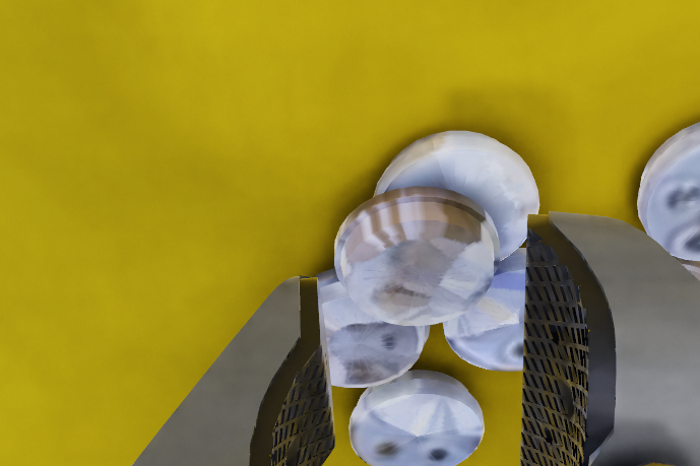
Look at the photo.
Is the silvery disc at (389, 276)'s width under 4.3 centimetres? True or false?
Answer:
true
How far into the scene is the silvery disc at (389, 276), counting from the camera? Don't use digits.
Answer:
thirteen centimetres
